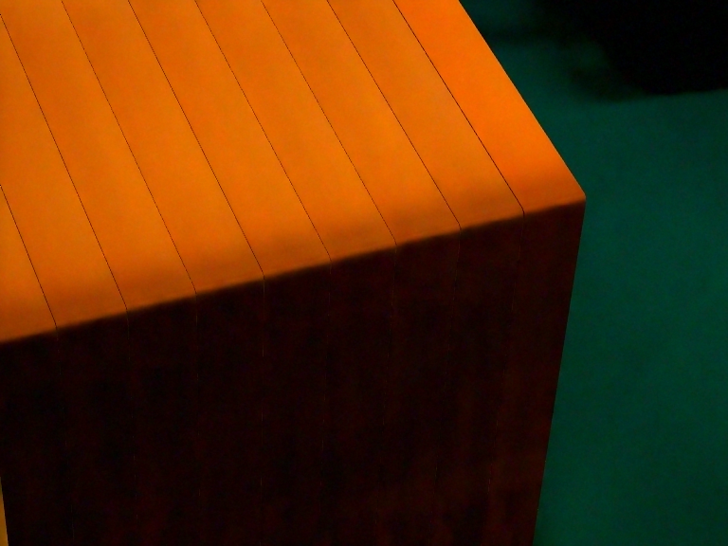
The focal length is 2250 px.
1. In three-dimensional space, how far apart are the surface at (381, 242) and the surface at (401, 434)? In inches, please.
1.8 inches
2. What's the length of the vector from the surface at (460, 256) to the surface at (437, 87)? In inches, please.
1.3 inches
3. Find the depth of the surface at (460, 256). In inches, please.
14.0 inches
